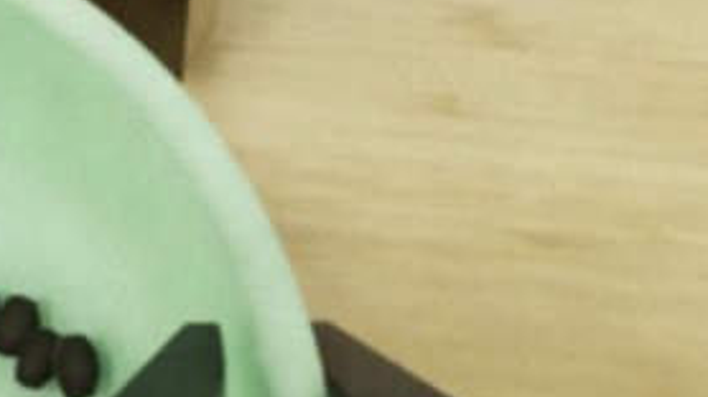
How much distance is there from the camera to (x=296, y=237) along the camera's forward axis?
23.9 cm

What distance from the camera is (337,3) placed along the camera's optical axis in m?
0.28

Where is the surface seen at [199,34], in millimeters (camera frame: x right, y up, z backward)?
(-40, 43, -247)

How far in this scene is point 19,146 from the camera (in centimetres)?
13.8

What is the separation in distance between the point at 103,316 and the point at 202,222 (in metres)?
0.04

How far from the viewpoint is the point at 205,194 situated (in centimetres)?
9.6

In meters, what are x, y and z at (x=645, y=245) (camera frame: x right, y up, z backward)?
(0.070, -0.011, -0.252)

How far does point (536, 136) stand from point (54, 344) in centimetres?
16.0

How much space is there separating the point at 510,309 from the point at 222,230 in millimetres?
153

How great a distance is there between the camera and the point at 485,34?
10.91 inches

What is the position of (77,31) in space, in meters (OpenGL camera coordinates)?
(-0.031, 0.019, -0.104)

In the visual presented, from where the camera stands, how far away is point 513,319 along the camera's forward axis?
0.24m

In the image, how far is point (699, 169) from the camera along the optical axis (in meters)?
0.27

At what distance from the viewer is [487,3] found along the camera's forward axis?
0.28m

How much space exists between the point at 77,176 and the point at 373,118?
0.13 metres

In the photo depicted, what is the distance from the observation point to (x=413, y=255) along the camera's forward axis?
24.1 centimetres
